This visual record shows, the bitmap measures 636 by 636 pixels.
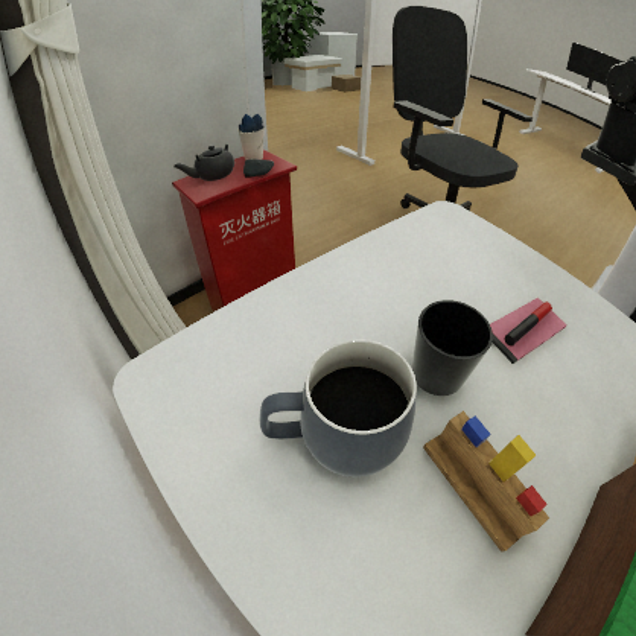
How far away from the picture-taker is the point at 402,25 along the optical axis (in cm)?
114.1

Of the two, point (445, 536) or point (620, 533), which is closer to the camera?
point (620, 533)

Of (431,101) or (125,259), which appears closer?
(125,259)

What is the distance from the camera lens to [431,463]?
29.4 centimetres

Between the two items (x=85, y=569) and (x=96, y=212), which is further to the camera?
(x=96, y=212)

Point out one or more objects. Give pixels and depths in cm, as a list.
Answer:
- dark container (443, 340): 36.3 cm
- grey cup (352, 434): 22.8 cm
- pink notepad (501, 327): 39.1 cm
- wooden block holder (511, 519): 23.0 cm
- teapot (207, 165): 97.3 cm

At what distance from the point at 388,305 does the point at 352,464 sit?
21.9cm

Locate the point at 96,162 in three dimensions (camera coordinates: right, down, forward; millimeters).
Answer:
(-481, -334, 643)

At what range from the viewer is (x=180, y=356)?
0.38 metres

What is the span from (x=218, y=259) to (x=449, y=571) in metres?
1.06

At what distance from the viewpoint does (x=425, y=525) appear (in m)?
0.26

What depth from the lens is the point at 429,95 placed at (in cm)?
140.3

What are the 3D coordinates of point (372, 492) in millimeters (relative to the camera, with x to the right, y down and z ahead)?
(43, 145, 280)

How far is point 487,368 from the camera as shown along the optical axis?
0.36 metres

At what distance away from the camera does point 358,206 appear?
1.99 metres

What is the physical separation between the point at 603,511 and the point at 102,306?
106.2 centimetres

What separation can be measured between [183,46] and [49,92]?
22.85 inches

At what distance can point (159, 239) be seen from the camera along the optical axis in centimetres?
126.6
